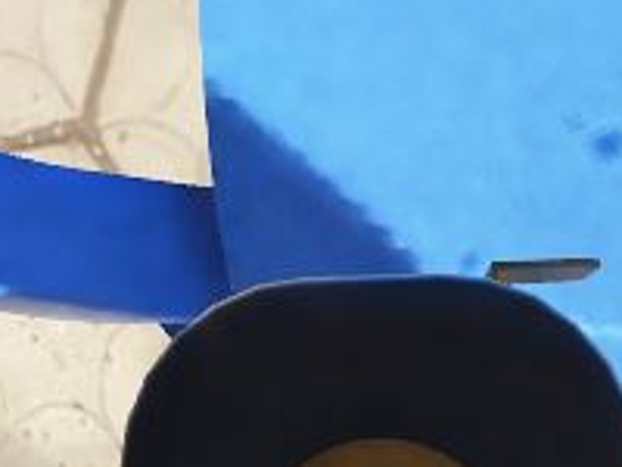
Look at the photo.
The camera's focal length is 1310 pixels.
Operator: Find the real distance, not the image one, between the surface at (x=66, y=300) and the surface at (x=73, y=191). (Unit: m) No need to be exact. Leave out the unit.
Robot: 0.03
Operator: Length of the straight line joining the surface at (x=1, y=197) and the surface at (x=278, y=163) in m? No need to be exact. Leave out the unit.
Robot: 0.09
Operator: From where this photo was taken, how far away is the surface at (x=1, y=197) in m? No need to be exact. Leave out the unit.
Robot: 0.36
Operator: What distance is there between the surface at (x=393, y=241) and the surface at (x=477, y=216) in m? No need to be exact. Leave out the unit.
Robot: 0.03
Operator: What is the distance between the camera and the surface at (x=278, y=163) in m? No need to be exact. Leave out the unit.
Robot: 0.41
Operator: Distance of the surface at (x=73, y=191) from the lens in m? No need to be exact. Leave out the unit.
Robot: 0.38
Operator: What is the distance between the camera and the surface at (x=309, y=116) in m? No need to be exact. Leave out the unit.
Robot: 0.40
